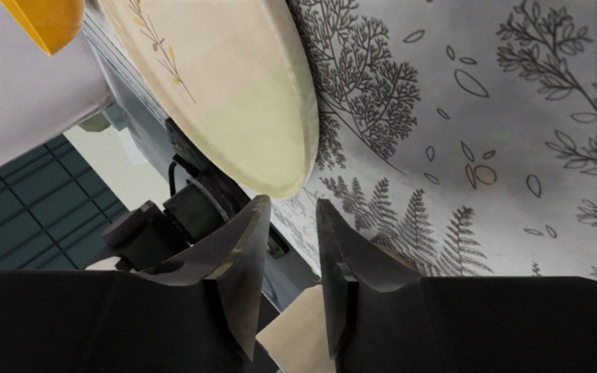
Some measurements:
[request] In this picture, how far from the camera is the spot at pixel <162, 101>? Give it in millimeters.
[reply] ~289 mm
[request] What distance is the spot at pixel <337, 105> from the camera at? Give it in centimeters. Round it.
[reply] ~14 cm
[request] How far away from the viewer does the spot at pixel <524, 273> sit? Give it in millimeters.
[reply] ~125 mm
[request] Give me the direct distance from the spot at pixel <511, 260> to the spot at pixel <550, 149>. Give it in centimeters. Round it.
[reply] ~5 cm
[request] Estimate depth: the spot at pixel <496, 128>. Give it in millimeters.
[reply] ~97 mm
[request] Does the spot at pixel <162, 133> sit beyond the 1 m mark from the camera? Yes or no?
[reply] no
